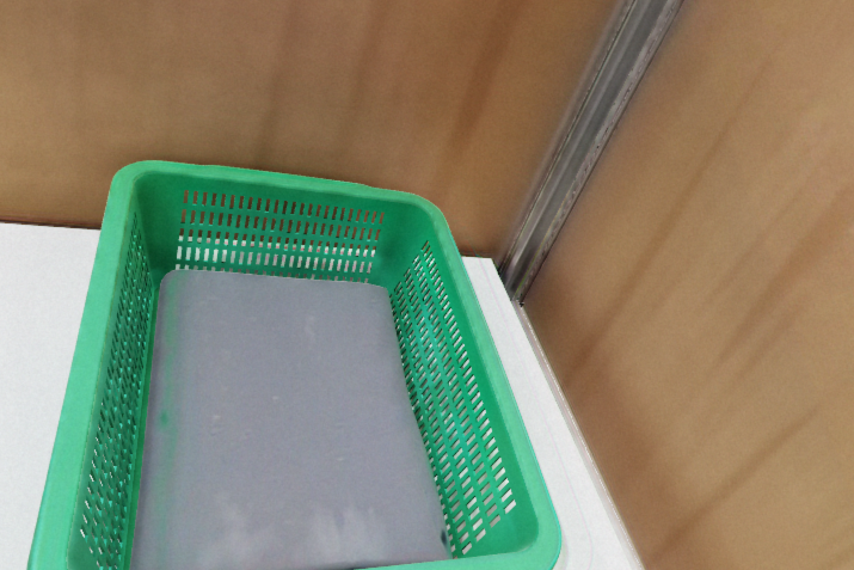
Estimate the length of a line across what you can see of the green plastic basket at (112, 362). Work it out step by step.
Physical size ≈ 26.5 cm
Edge pixels: (63, 402), (509, 385)
Size in pixels = √((509 - 63)² + (402 - 385)²) = 446 px
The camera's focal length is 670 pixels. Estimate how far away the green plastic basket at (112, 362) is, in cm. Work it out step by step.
Distance = focal length × physical size / size in pixels = 670 × 26.5 / 446 = 39.8 cm
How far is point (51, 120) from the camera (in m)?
0.529
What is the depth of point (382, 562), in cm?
40.3
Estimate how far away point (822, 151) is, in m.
0.440
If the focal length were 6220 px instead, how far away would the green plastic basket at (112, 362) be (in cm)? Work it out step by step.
Distance = focal length × physical size / size in pixels = 6220 × 26.5 / 446 = 369.6 cm
